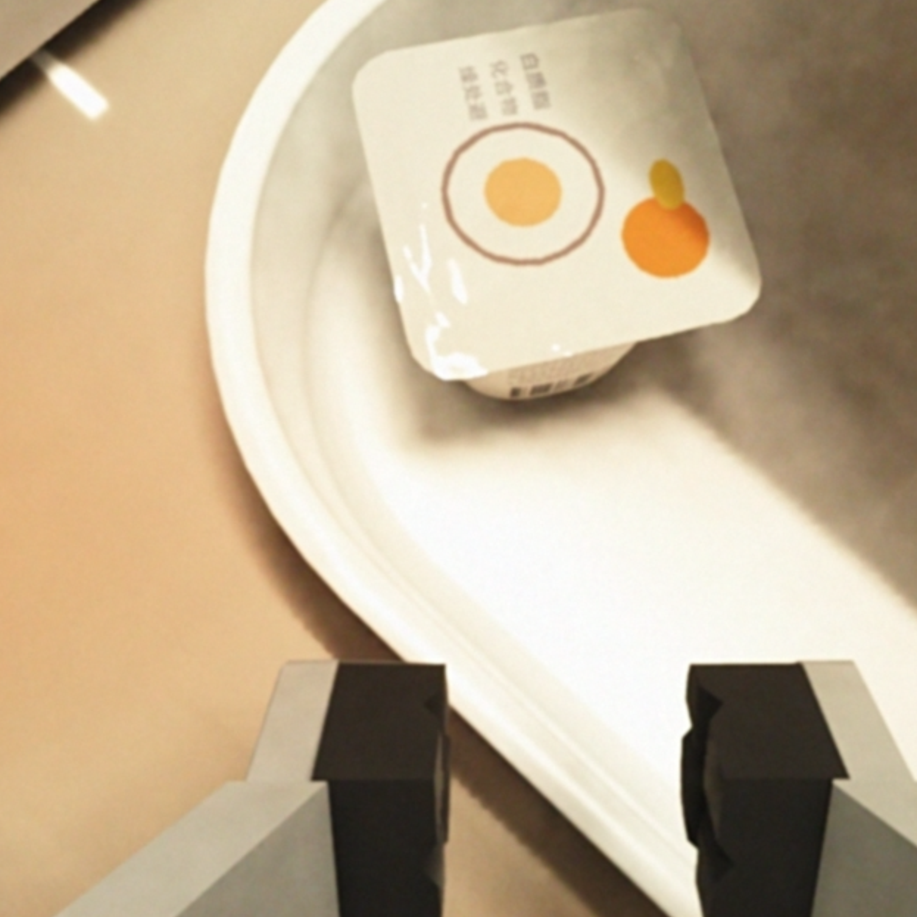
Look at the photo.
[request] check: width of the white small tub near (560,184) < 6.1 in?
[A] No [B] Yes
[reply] B
